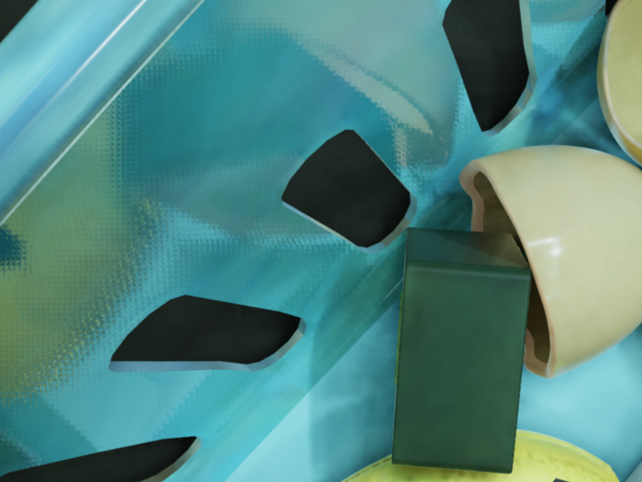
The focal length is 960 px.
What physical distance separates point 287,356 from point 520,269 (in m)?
0.060

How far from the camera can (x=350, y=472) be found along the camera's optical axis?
202 millimetres

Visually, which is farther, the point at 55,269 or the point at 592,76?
the point at 592,76

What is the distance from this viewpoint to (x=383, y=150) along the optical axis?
14.9cm

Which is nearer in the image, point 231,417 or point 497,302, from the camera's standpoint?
point 497,302

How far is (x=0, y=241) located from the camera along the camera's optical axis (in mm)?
80

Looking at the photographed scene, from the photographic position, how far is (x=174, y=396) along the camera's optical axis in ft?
0.532

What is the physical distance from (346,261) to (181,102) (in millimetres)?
98

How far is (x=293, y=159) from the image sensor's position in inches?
4.82

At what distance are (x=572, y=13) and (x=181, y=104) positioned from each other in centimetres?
10.2

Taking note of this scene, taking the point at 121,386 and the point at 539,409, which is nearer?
the point at 121,386

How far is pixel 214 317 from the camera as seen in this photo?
0.208m

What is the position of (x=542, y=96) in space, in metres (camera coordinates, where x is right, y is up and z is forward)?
(0.045, 0.029, 0.192)

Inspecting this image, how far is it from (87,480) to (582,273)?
11.9cm

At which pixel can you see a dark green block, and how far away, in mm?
(463,384), 161 mm

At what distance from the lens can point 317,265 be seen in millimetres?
170

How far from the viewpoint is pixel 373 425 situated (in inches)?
7.94

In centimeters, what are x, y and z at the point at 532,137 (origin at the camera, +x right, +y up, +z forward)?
(4.3, 2.1, 19.6)
